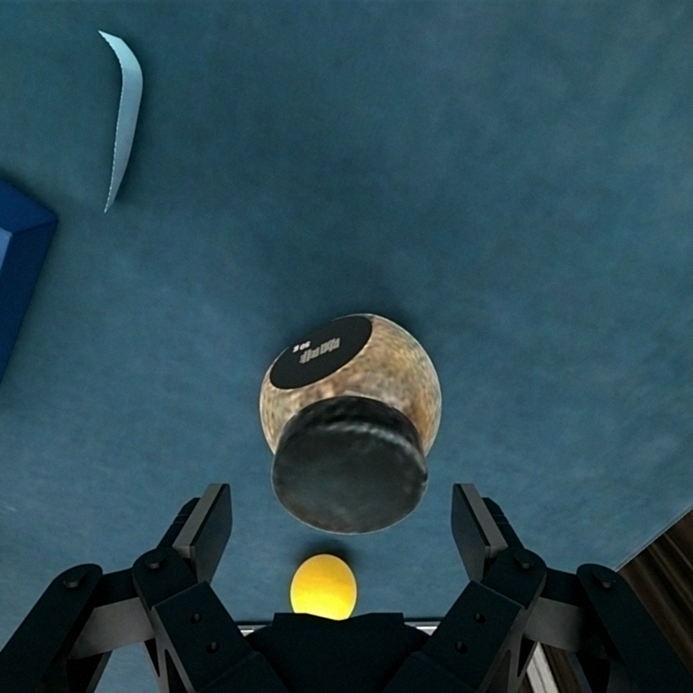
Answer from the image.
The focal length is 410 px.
the curved strip fingertip range - 19.4 cm
pixel x=590, y=498 side relative to gripper (left/right) - Right
left-right and up-down from the tool axis to pixel x=616, y=253 - Right by 14.5 cm / up by 9.5 cm
gripper advance to level with pixel x=243, y=464 - 12.1 cm
estimated depth of pixel x=616, y=253 - 21.9 cm
forward distance from the jaw tips along the tool axis to pixel x=590, y=498 - 12.5 cm
